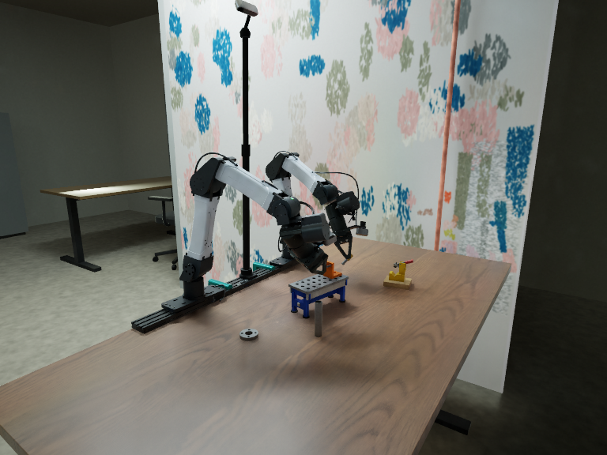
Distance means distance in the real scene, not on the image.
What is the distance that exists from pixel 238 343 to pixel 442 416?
1220 mm

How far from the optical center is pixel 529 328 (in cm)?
261.9

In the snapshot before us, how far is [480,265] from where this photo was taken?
5.307 feet

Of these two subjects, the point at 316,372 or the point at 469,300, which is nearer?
the point at 316,372

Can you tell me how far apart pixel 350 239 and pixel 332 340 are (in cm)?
44.6

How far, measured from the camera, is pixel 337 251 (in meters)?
1.81

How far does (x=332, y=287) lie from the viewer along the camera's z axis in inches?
47.37

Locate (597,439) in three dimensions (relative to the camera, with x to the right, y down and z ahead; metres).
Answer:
(1.260, 0.910, 1.667)

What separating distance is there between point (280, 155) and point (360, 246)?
2.157 feet

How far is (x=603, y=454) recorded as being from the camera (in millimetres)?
1589

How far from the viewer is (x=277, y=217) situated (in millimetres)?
1016

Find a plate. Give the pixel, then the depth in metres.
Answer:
[309, 282], 1.196 metres

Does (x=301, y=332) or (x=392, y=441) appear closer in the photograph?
(x=392, y=441)

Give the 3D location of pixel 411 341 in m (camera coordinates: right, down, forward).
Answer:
(0.285, 0.302, 1.028)

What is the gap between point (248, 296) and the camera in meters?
1.31

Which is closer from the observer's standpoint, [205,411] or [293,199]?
[205,411]

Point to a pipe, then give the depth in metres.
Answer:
(318, 306), 1.024 metres

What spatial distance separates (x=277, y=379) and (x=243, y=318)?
315 mm

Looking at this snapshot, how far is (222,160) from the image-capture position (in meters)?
1.06
